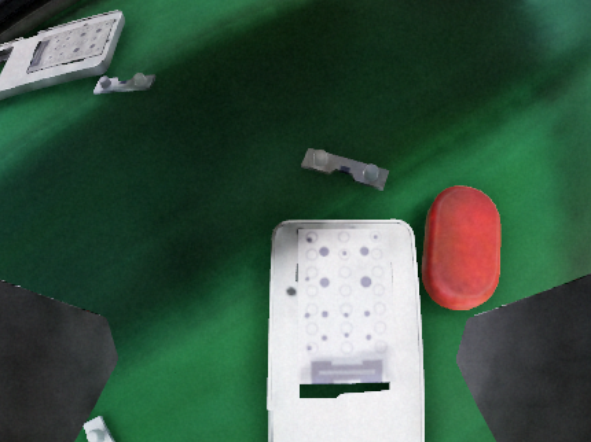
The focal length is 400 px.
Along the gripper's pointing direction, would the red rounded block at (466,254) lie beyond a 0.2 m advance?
Nope.
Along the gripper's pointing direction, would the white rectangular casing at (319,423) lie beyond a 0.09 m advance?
Nope.
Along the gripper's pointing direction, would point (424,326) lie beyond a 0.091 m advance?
Nope.
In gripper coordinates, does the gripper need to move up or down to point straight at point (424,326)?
Down.
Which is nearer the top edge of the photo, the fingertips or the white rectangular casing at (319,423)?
The fingertips.
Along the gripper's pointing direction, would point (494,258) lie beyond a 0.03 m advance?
Yep.
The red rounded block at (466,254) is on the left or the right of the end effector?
Right.
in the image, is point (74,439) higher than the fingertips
Nope.
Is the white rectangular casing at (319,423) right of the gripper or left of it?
Right.
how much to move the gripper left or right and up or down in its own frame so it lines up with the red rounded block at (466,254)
0.074 m to the right, 0.019 m down.
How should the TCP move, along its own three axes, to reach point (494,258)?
0.087 m to the right, 0.020 m down, 0.077 m forward.
